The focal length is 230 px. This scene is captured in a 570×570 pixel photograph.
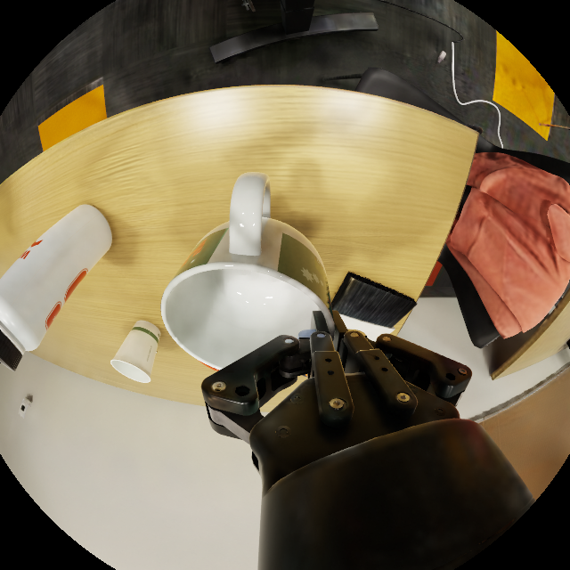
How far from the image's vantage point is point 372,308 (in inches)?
13.38

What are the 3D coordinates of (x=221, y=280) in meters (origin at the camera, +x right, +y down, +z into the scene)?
(-0.062, -0.004, 0.216)

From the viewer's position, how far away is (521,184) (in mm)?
256

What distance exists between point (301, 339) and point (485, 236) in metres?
0.550

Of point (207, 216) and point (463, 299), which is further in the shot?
point (463, 299)

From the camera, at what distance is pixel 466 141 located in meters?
0.176

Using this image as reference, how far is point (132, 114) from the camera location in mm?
166

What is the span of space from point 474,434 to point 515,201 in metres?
0.576

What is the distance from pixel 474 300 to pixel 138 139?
730 millimetres

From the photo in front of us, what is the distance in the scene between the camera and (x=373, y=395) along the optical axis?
7.9cm

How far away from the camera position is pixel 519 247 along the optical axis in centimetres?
29.7

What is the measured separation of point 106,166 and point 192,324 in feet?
0.795

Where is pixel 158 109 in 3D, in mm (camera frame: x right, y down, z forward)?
(-136, -190, 168)

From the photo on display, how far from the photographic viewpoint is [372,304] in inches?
13.16

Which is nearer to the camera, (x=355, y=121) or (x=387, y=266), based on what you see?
(x=355, y=121)

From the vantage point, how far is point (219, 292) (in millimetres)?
218

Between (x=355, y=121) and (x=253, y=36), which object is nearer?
(x=355, y=121)
